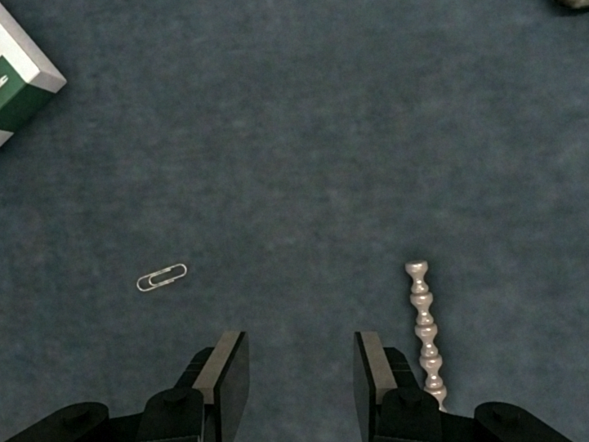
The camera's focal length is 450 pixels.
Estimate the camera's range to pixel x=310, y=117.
22.9 centimetres or so.
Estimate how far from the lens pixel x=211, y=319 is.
I'd estimate 24.1 centimetres.
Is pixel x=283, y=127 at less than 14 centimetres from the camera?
No.
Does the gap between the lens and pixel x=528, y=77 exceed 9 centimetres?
Yes.
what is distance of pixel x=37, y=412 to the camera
Its depth is about 25.5 centimetres.
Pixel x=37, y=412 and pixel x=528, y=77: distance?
Straight line: 31.3 centimetres.
